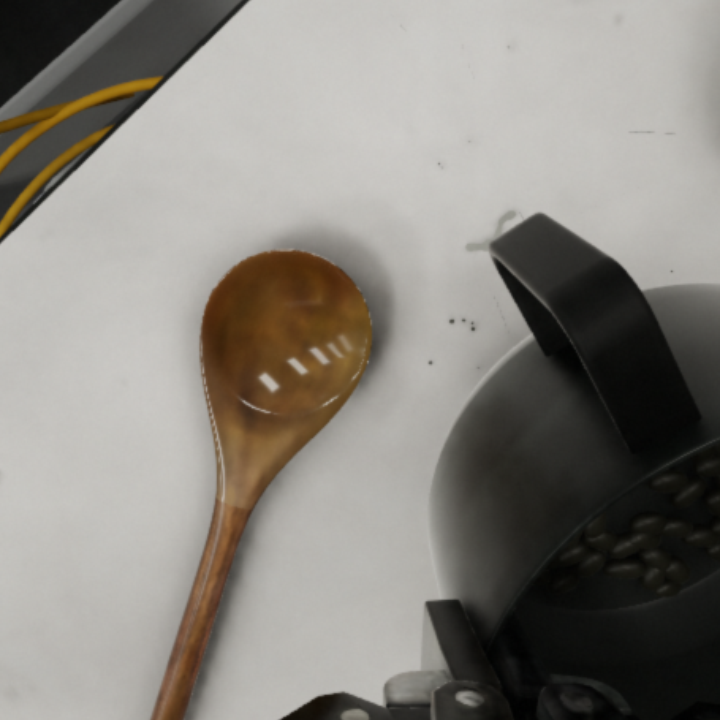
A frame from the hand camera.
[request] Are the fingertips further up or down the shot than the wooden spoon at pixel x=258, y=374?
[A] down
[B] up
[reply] [A] down
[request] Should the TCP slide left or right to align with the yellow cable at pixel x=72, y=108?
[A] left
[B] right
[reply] [A] left
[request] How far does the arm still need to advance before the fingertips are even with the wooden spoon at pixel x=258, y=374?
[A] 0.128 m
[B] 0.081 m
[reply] [B] 0.081 m
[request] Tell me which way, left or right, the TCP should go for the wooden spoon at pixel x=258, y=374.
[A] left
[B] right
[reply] [A] left
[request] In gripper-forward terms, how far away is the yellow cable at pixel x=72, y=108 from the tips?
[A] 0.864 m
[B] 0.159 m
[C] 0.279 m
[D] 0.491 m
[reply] [C] 0.279 m
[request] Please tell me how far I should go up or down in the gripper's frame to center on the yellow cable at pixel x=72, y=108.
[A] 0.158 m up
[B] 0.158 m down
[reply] [A] 0.158 m up
